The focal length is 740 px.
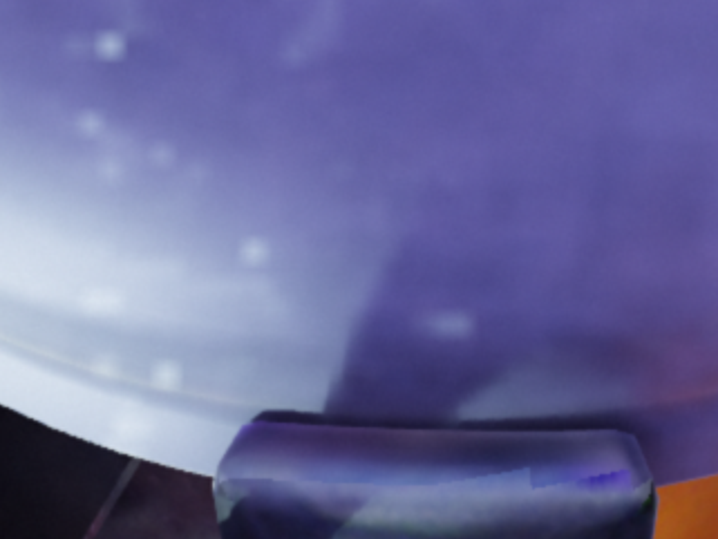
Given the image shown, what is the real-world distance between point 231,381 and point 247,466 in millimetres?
11

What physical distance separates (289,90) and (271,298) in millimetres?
20

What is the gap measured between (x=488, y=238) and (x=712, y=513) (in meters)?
0.14

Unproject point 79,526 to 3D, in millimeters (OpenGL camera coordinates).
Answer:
(-331, -288, -784)

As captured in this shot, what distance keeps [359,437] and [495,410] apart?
19 millimetres

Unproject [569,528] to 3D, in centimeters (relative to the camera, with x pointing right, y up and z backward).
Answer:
(2.3, -2.9, -7.6)

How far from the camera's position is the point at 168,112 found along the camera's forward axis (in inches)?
2.51

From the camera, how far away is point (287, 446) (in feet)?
0.29

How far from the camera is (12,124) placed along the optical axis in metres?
0.07

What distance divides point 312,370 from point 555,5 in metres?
0.04

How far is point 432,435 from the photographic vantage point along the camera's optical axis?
0.09 metres

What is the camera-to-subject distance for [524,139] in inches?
2.36

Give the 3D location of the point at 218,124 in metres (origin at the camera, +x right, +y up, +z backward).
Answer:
(-0.012, 0.013, -0.064)

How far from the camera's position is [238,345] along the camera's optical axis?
7.5 centimetres

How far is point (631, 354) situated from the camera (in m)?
0.07

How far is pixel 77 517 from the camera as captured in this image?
0.78 m

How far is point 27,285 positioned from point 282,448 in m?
0.04

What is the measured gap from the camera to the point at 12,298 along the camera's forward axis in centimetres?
7.8
